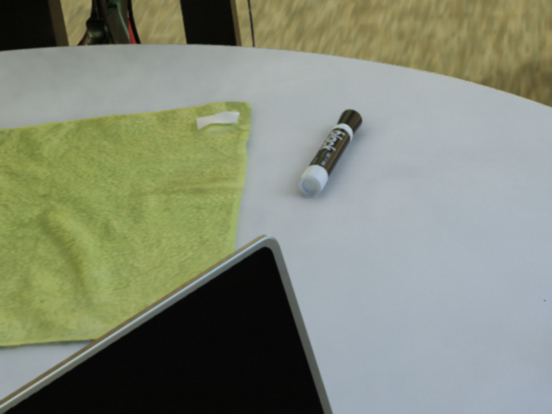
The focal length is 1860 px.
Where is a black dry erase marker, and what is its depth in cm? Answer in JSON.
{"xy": [316, 172], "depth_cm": 141.5}
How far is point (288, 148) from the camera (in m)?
1.498
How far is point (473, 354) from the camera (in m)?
1.197
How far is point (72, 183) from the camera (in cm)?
148.3
